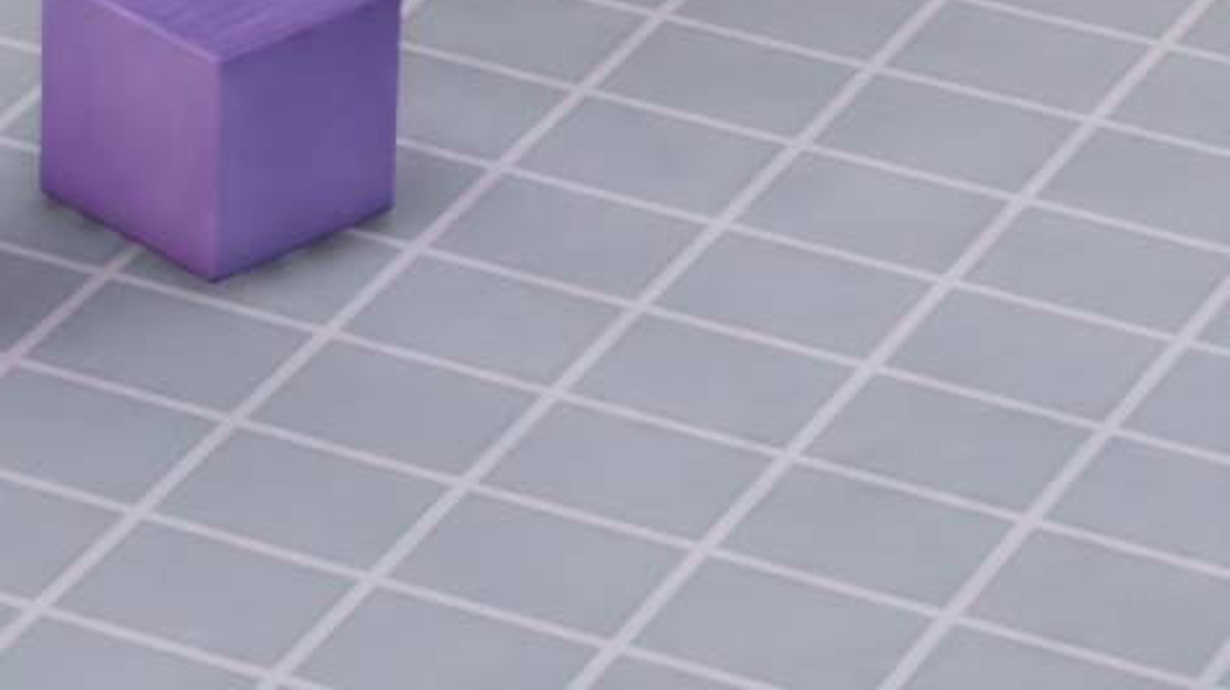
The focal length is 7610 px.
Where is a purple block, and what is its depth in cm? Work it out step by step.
Location: (181, 79)
Edge pixels: (41, 88), (398, 93)
Size in pixels = √((398 - 41)² + (93 - 88)²) = 357 px
True size ≈ 6.9 cm
Depth = focal length · true size / size in pixels = 7610 · 6.9 / 357 = 147.1 cm
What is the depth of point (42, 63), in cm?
148.1
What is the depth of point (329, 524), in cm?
137.9
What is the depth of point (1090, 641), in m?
1.343
